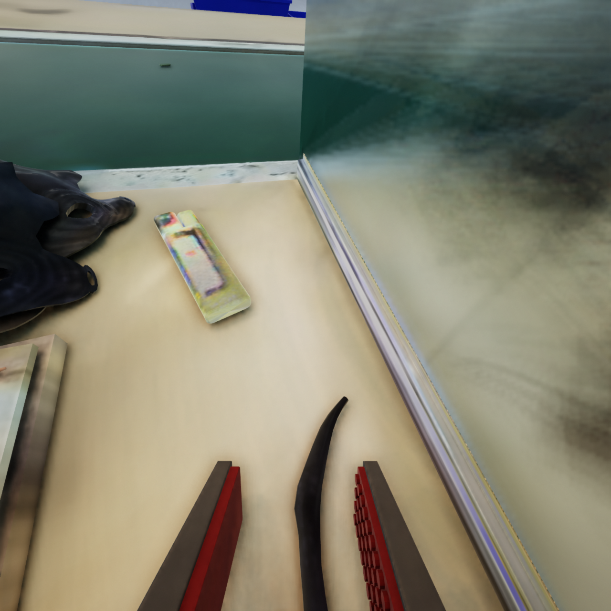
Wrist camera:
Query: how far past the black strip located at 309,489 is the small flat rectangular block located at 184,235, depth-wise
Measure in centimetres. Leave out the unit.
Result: 6.7
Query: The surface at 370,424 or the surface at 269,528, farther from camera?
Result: surface at 370,424
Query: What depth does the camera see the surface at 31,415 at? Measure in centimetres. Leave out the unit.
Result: 10.3
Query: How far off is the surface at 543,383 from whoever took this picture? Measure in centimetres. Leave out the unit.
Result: 6.9
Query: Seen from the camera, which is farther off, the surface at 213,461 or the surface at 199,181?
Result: surface at 199,181
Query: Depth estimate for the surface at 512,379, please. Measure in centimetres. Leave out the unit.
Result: 7.8
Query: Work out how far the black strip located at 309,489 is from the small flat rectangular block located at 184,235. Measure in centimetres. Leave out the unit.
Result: 15.1
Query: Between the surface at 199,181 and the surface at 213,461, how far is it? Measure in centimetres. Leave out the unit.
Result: 21.0
